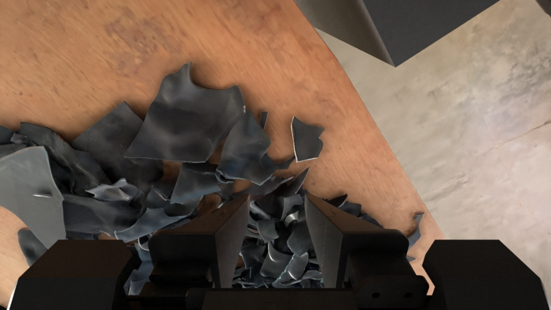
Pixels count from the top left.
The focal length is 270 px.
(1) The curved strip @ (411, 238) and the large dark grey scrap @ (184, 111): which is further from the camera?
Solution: the curved strip
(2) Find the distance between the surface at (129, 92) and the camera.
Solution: 242 mm
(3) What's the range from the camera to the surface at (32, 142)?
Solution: 262 mm
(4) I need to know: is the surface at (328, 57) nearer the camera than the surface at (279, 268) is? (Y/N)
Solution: Y
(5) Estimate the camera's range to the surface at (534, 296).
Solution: 88 mm
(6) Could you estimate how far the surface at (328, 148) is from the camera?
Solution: 268 mm
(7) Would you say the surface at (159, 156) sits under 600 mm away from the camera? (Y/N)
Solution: Y
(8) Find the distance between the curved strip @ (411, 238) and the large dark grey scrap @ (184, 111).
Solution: 296 mm
